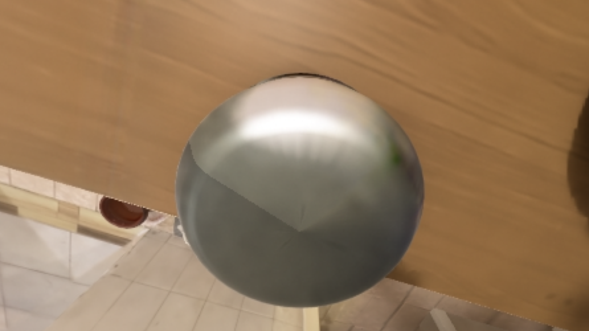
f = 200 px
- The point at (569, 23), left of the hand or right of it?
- right
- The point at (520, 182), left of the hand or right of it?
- right
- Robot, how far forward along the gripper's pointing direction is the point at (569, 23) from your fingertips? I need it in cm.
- 5.8 centimetres
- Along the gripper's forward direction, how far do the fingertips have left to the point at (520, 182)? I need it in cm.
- 6.5 centimetres
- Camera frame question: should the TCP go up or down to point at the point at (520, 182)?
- up
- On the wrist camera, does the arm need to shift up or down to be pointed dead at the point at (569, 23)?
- up
